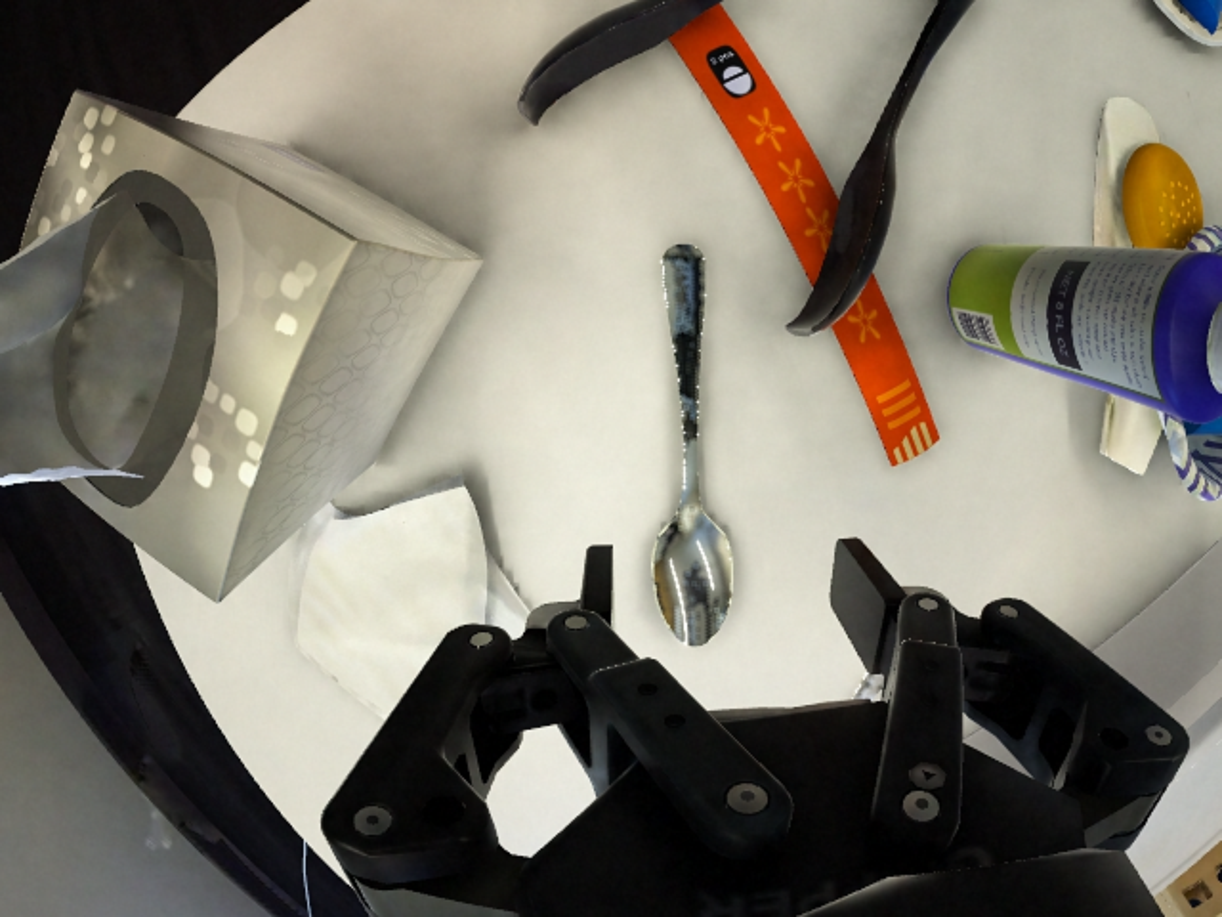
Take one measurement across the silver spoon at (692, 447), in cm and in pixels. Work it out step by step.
Physical size: about 17.8 cm
Edge pixels: (692, 244), (692, 645)
Size in the image = 645 - 244 = 401 px
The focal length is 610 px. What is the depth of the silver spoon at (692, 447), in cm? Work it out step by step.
Distance from the camera = focal length * physical size / size in the image = 610 * 17.8 / 401 = 27.1 cm
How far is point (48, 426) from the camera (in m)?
0.127
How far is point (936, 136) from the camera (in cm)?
22.1
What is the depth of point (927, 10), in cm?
20.1
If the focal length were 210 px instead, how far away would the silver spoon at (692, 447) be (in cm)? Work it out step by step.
Distance from the camera = focal length * physical size / size in the image = 210 * 17.8 / 401 = 9.3 cm
